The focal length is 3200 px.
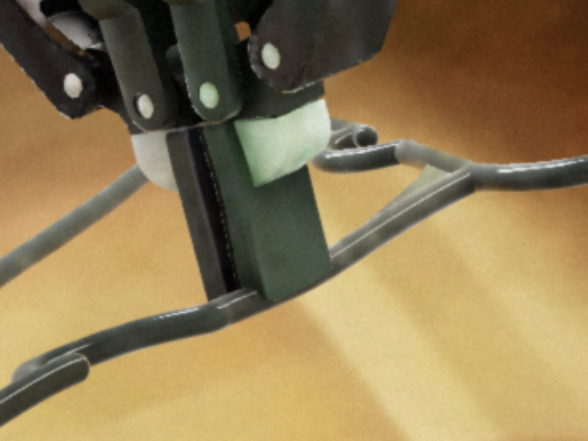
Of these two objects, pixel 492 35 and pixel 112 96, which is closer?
pixel 112 96

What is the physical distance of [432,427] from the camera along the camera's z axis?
1870mm

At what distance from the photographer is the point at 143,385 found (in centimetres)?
188.5

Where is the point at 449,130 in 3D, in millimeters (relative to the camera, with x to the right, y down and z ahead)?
(99, -57, 2035)

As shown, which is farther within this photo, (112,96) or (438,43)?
(438,43)

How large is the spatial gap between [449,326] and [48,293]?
24.3cm

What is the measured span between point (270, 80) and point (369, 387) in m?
1.281

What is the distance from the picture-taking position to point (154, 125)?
63.8cm

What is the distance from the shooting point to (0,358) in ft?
6.221

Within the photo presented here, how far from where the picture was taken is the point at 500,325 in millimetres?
1925

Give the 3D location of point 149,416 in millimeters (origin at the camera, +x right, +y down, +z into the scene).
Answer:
(-84, 114, 1869)

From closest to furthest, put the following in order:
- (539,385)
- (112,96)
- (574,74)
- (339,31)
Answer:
(339,31) → (112,96) → (539,385) → (574,74)

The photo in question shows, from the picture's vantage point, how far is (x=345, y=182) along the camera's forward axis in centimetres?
200.1

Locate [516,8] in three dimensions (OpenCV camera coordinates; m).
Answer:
(0.147, -0.140, 2.113)

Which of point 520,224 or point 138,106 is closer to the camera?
point 138,106

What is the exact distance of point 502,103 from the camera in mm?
2053

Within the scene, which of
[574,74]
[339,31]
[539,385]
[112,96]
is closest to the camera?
[339,31]

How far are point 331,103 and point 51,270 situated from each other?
0.743 ft

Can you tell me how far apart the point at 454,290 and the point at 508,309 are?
0.036 m

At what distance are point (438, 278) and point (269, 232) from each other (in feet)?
4.313

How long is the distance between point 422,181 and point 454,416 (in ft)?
3.834

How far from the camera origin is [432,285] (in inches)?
76.58

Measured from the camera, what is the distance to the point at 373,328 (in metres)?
1.920
